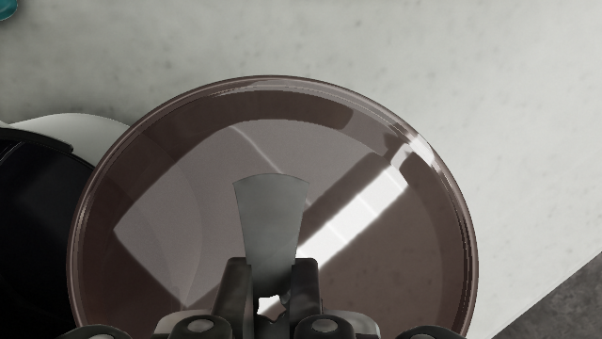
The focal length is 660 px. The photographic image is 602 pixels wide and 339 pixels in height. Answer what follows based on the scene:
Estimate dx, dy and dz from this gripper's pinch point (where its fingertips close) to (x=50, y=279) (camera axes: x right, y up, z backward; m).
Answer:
(-0.109, -0.019, -0.133)

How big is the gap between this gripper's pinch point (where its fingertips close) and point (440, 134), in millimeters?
143

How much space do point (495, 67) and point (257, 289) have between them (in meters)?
0.168

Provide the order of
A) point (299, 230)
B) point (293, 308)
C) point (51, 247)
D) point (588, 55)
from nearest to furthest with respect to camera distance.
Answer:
point (293, 308) < point (299, 230) < point (588, 55) < point (51, 247)

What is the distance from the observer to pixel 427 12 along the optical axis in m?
0.277

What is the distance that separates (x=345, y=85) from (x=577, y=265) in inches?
5.29

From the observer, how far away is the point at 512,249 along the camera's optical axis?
0.979 ft

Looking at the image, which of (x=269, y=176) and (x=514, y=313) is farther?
(x=514, y=313)

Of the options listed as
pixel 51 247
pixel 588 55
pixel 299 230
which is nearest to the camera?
pixel 299 230

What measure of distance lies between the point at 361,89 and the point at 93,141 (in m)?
0.115

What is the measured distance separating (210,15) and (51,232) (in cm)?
12.2

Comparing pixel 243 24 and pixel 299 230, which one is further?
pixel 243 24

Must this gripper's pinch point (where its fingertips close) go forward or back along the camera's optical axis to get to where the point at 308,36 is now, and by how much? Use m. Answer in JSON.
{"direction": "forward", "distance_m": 0.108}

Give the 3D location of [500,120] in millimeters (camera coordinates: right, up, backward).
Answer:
(87, 22, -286)

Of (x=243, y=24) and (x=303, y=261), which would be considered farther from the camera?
(x=243, y=24)

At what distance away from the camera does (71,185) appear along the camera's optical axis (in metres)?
0.295

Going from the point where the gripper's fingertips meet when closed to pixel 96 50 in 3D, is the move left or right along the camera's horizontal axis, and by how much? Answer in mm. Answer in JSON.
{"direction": "left", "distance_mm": 81}

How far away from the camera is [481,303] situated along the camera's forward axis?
11.97 inches

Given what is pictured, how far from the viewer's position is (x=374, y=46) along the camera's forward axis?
0.280 m

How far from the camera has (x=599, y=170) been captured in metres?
0.290

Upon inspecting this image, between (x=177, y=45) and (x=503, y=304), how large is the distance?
0.619 ft

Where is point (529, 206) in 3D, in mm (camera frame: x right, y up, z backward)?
(102, -17, -294)

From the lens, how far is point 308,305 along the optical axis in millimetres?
141

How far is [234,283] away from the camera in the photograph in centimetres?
15.2

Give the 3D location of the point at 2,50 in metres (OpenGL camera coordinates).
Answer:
(-0.129, 0.052, -0.284)

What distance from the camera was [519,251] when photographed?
11.75 inches

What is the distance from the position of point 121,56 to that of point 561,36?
0.188 metres
